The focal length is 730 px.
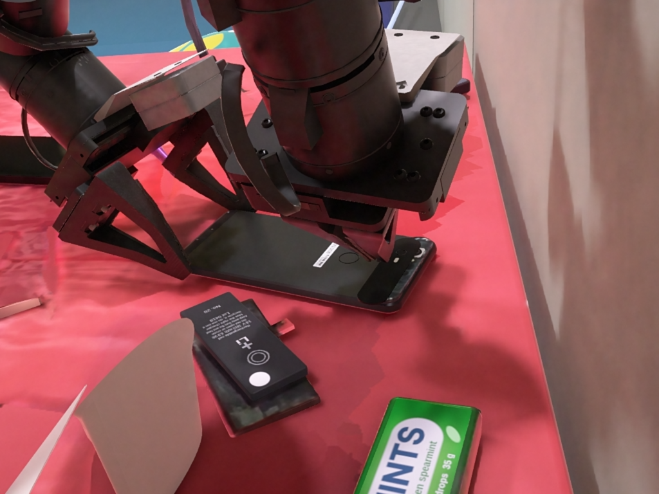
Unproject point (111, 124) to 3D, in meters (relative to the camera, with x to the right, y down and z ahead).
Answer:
(-0.131, -0.074, 0.440)

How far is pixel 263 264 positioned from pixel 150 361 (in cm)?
16.1

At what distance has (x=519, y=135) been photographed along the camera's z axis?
534 millimetres

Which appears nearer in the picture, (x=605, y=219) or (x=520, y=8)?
(x=605, y=219)

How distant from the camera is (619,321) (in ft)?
0.91

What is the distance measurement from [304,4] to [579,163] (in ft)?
0.52

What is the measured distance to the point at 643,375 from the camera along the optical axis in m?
0.25

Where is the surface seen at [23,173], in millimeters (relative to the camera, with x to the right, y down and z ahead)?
(-254, -61, 606)

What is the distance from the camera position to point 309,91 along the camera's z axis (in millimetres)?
281

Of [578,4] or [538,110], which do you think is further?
[538,110]

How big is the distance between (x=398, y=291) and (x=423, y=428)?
0.12m

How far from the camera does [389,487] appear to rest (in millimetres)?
284

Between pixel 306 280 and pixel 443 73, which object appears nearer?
pixel 443 73

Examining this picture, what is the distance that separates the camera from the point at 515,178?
56.2 centimetres

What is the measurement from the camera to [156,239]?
0.44 meters

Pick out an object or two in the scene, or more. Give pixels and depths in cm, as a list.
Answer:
- black phone battery (230, 340): 39.0 cm

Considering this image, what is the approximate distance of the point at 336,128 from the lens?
11.72 inches

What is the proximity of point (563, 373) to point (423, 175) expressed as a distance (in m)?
0.15
